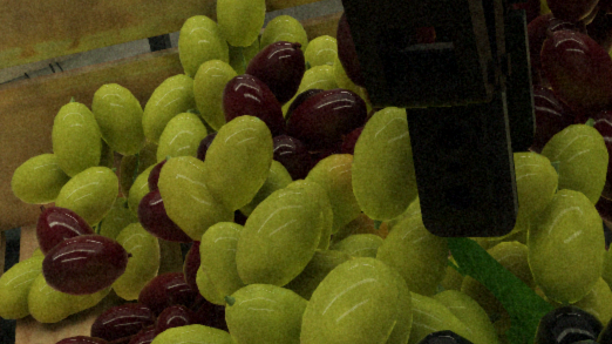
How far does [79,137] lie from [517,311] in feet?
0.647

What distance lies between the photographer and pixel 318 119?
1.323 ft

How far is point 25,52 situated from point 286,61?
14.3cm

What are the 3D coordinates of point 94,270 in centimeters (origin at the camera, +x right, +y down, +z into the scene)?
(-6.4, 3.0, 39.0)

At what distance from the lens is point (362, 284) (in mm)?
282

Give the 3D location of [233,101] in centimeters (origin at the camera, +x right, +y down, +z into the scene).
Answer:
(-2.3, -2.2, 40.7)

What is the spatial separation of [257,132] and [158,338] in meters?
0.064

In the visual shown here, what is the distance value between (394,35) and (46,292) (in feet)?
0.736

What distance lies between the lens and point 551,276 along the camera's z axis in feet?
1.060

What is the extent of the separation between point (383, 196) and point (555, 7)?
115mm

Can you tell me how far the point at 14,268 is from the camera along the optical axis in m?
0.478

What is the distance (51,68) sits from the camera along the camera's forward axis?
2088 mm

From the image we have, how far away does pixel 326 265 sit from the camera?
33.9 cm

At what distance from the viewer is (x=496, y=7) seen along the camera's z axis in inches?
11.10

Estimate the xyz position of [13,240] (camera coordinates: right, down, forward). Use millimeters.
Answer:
(-126, 29, 555)

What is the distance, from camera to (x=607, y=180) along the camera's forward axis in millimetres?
369

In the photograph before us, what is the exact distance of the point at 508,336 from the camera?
1.195 ft
